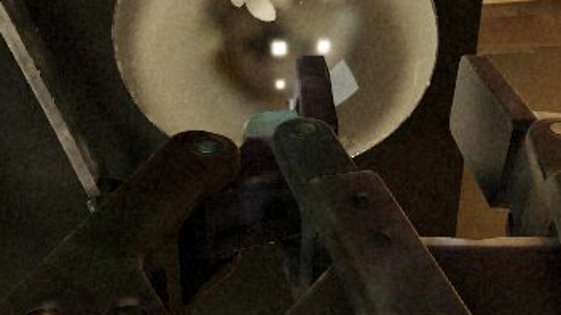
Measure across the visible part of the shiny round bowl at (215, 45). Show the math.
Real size ≈ 12.4 cm
Edges: (116, 2), (437, 29)
Size in the image = √((437 − 116)² + (29 − 2)²) = 322 px
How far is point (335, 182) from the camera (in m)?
0.102
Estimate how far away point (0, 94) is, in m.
0.346
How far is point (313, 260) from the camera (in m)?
0.105
